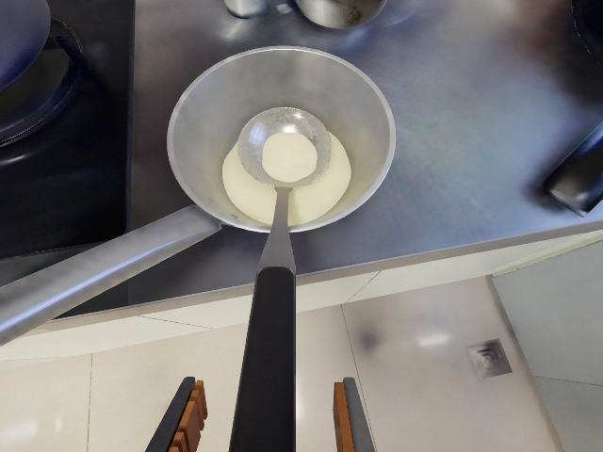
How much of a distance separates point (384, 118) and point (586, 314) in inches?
28.87

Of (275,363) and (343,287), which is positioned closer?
(275,363)

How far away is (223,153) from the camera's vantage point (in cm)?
29.4

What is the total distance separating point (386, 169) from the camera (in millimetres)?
222

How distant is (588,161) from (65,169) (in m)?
0.504

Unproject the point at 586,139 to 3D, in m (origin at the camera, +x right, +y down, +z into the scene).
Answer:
(0.272, -0.082, 0.287)

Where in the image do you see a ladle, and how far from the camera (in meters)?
(271,369), 0.110 meters

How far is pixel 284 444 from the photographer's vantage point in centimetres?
9.1

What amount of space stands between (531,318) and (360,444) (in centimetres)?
95.2

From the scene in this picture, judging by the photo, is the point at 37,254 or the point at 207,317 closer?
the point at 37,254

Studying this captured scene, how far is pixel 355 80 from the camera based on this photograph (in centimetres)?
26.2

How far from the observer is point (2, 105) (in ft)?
1.043

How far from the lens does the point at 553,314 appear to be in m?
0.730

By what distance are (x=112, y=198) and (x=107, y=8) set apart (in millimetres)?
282

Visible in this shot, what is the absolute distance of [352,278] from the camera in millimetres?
512

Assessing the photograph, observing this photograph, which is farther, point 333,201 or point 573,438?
point 573,438

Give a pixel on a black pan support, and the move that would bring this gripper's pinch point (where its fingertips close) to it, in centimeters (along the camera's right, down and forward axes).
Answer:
[69,48], offset (-23.6, -24.9, 21.4)

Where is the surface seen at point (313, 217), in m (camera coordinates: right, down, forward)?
(0.011, -0.008, 0.269)

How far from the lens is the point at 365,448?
0.081 meters
